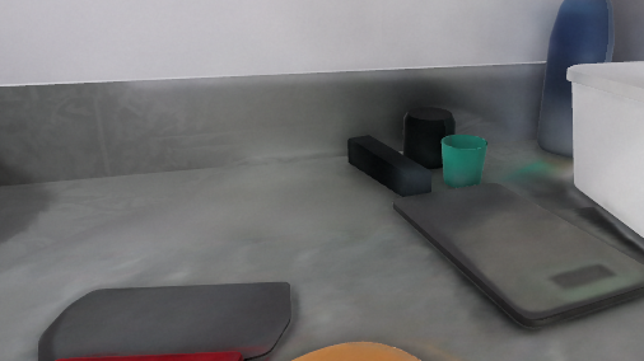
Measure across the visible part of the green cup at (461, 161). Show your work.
Physical span ≈ 4.7 cm
Edges: (443, 161), (484, 161)
Apparent span = 484 − 443 = 41 px
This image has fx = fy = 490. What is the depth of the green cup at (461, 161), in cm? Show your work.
Depth = focal length × physical span ÷ apparent span = 490 × 4.7 ÷ 41 = 56.2 cm
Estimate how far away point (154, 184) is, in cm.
57.4
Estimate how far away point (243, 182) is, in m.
0.58
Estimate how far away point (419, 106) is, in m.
0.67
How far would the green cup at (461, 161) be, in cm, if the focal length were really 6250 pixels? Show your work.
Depth = focal length × physical span ÷ apparent span = 6250 × 4.7 ÷ 41 = 716.5 cm
